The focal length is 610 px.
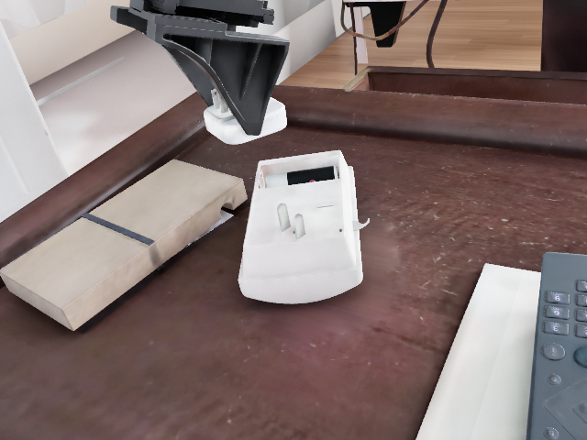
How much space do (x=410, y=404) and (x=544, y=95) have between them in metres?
0.47

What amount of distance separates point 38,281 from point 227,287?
0.398 feet

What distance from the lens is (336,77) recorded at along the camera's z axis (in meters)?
2.41

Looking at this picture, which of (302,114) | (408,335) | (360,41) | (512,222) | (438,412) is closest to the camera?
(438,412)

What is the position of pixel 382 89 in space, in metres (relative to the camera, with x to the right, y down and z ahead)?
(0.109, -0.162, 0.750)

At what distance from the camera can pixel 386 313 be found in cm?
34.1

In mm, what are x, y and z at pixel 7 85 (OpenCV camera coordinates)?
(-721, -339, 1530)

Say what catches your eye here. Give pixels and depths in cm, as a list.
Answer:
- white box [319, 238]: 34.2 cm
- brown notebook [156, 226]: 41.9 cm

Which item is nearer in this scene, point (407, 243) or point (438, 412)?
point (438, 412)

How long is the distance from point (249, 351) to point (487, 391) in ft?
0.42

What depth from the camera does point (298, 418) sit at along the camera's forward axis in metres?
0.29

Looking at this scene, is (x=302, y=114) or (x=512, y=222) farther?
(x=302, y=114)

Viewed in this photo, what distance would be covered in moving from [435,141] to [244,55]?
0.17 meters

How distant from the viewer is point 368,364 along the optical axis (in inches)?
12.33

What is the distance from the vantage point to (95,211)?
0.45 m

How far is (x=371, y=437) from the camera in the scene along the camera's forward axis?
27.7 cm

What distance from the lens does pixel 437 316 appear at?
0.33m

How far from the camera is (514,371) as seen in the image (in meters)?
0.29
